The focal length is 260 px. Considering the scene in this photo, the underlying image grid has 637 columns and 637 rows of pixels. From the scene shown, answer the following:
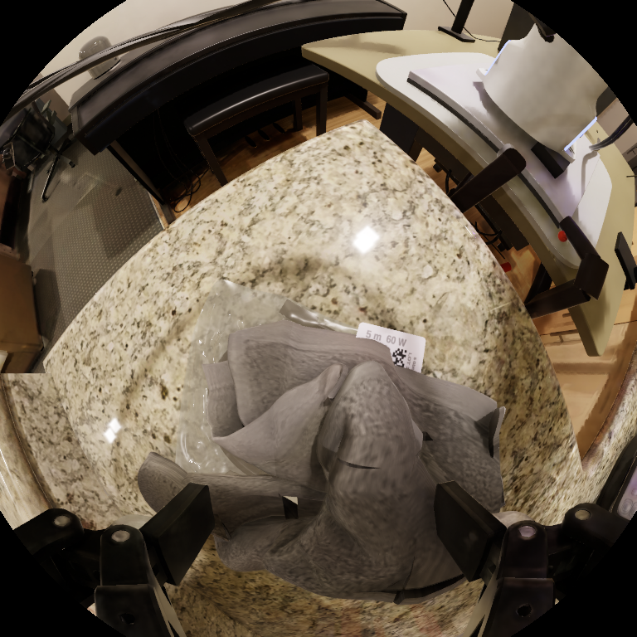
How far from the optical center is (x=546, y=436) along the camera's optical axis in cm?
17.5

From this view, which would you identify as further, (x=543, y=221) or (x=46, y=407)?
(x=543, y=221)

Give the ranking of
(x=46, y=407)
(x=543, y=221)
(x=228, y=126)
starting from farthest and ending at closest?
(x=228, y=126)
(x=543, y=221)
(x=46, y=407)

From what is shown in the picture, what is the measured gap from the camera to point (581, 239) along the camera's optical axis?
15.8cm

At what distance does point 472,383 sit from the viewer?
18.4cm

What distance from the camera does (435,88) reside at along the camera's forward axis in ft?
0.677

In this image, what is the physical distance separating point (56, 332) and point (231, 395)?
186.0 centimetres

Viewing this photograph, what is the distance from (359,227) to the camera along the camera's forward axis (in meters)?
0.201

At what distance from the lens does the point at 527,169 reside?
191 millimetres

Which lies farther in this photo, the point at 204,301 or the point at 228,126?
the point at 228,126

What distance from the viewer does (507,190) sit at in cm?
21.1

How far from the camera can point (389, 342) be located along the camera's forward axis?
0.534 feet

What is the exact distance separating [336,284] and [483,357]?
0.465ft

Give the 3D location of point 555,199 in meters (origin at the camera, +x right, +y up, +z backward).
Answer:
(0.281, 0.141, -0.187)

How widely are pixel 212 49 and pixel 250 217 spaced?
83.1cm

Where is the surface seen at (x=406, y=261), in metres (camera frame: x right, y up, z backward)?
(0.072, 0.046, -0.197)

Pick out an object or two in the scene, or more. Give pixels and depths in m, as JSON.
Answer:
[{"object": "grey towel", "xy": [338, 442], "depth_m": 0.087}, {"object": "piano stool", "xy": [234, 98], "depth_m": 0.651}]

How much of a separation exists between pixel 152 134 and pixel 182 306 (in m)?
1.288
